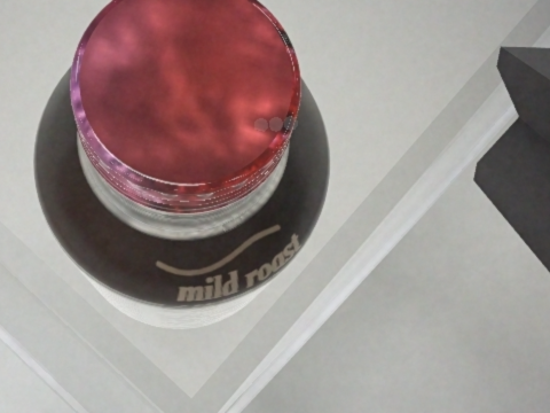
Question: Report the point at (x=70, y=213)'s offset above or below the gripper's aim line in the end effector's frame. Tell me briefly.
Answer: Move the gripper 3.6 cm down.

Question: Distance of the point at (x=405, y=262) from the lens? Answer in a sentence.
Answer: In this image, the depth of the point at (x=405, y=262) is roughly 25.9 cm.

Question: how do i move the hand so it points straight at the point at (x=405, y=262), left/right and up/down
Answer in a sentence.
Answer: To line the gripper up with the point at (x=405, y=262), it should move 7.2 cm to the right and 9.6 cm down.

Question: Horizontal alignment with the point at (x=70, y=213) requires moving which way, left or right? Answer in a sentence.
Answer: Relative to the end effector, the point at (x=70, y=213) falls on the left.

